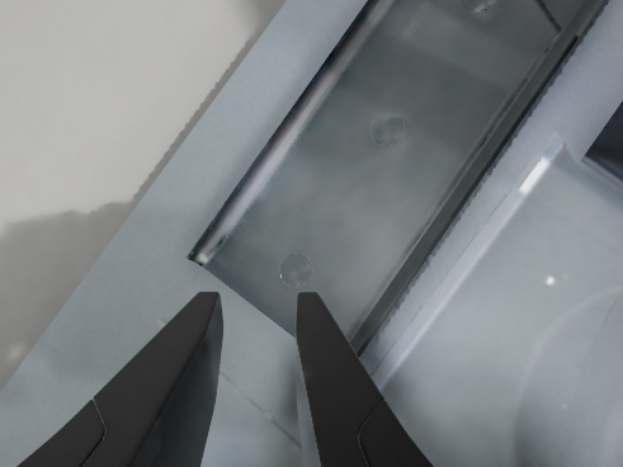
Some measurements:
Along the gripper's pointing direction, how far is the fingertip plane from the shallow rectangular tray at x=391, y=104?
0.101 m
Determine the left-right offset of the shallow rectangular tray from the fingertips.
right 0.038 m
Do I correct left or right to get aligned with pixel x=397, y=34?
right
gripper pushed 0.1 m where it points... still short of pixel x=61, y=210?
no
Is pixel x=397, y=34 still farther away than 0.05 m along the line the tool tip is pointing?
yes
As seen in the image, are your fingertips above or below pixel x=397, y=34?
below
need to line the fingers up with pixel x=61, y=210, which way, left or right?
left
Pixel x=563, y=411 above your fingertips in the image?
no
